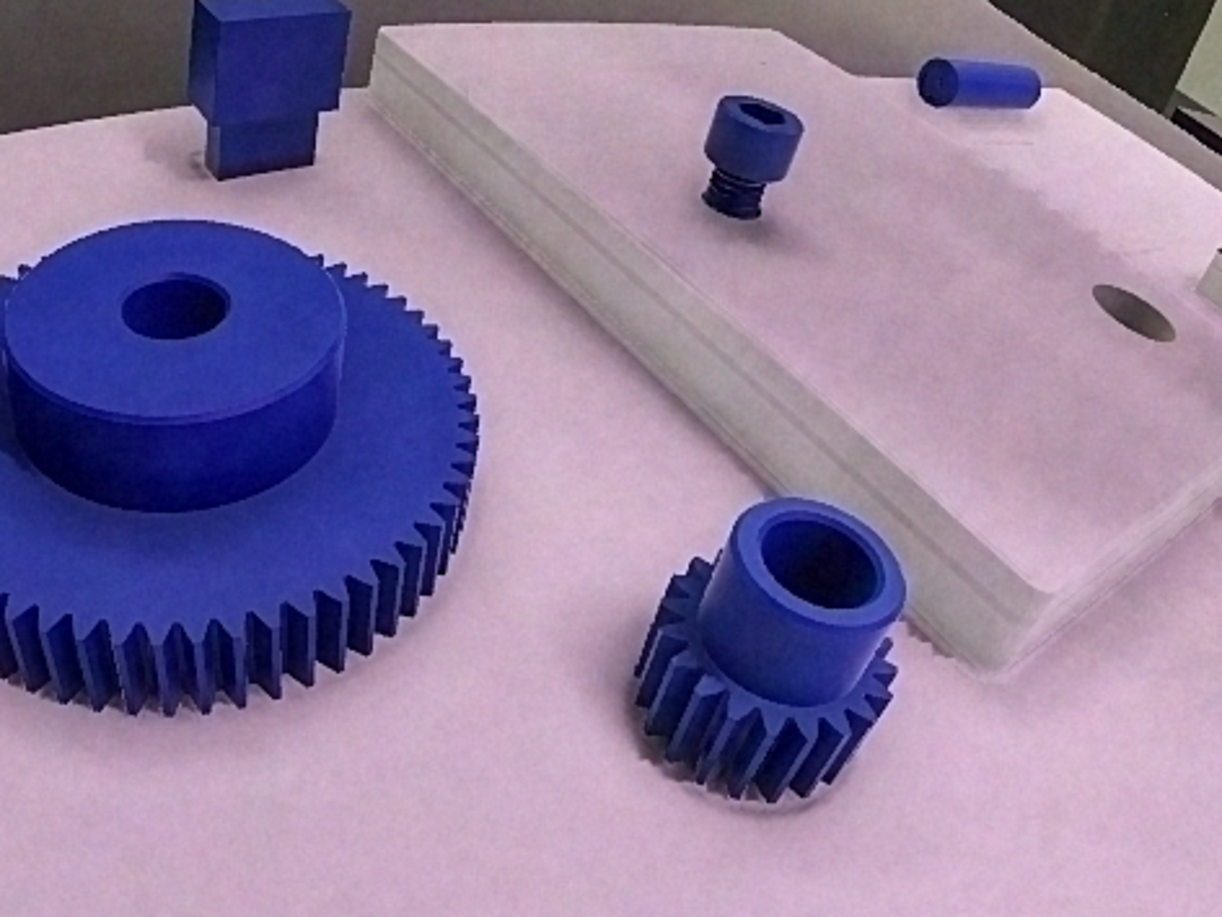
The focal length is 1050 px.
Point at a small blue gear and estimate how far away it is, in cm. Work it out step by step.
Position in the image: (723, 664)
Opposite edges: (711, 779), (844, 513)
Span in pixels = sqrt((844 - 711)**2 + (779 - 513)**2) = 297 px
True span ~ 2.6 cm
Depth = focal length * true span / span in pixels = 1050 * 2.6 / 297 = 9.2 cm
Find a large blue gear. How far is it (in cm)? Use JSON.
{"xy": [231, 524], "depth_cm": 8.3}
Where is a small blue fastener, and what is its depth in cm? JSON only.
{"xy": [739, 143], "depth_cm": 13.8}
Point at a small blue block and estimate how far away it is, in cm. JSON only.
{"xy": [239, 71], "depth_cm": 12.9}
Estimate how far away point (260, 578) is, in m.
0.080
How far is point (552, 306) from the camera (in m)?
0.140
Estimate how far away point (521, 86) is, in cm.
16.3
